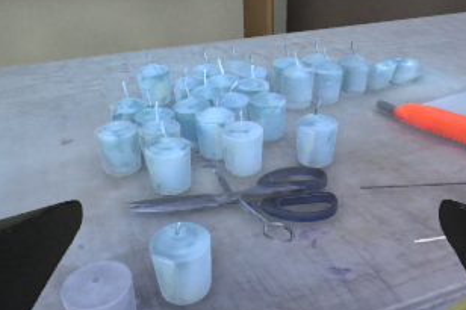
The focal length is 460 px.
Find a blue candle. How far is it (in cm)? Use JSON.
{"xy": [185, 241], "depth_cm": 28.0}
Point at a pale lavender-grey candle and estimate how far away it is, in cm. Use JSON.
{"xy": [86, 295], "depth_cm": 24.6}
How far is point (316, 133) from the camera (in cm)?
40.9
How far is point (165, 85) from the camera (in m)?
0.546
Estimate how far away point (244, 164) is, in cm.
41.1
